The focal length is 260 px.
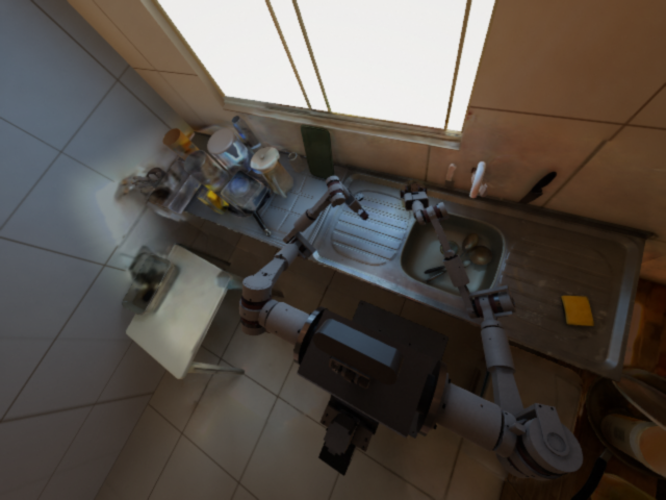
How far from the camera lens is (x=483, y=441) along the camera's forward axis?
532mm

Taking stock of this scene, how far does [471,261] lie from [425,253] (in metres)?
0.21

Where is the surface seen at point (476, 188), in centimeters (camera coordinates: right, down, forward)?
(43.7, -18.9, 79.2)

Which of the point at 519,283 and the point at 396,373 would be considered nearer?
the point at 396,373

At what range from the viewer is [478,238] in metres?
1.20

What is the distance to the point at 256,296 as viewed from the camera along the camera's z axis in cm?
74.3

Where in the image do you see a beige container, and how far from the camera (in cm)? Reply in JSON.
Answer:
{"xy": [275, 176], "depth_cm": 133.4}

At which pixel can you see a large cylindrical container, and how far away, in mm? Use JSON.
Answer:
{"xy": [227, 139], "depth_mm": 1424}

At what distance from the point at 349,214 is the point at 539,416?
1.00 m

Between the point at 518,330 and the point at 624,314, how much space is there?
0.34m

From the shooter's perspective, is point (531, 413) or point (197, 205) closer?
point (531, 413)

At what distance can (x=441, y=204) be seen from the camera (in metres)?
0.83

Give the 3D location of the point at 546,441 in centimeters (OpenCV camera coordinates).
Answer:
(39.5, 35.3, 47.9)

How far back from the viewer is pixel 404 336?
5.092 ft

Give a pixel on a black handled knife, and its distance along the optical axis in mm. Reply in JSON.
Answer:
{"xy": [527, 199], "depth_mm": 1035}

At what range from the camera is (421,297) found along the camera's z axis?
1.08m

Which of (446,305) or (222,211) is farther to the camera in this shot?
(222,211)

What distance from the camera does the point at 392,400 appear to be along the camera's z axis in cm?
54.8

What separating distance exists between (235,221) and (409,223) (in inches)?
37.60

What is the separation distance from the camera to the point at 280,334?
72.3 cm
